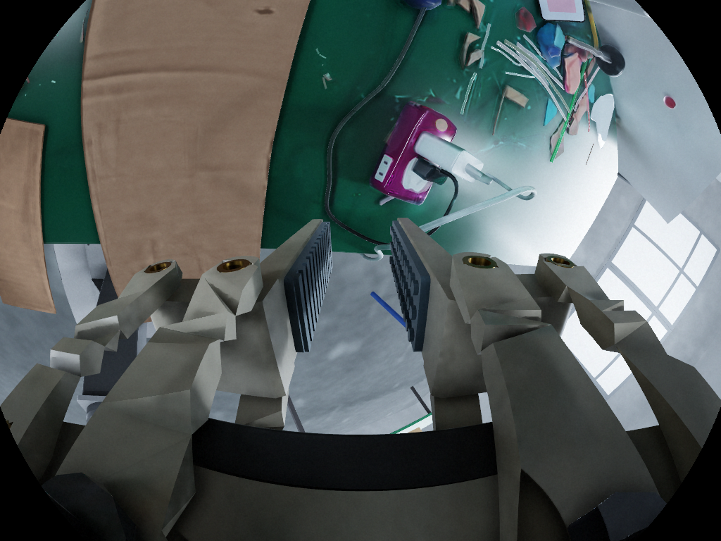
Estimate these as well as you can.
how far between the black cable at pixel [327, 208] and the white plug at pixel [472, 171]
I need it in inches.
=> Roughly 6.0 in
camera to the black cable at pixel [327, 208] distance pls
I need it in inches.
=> Roughly 11.0 in
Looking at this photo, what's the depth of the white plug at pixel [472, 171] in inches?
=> Roughly 8.2 in
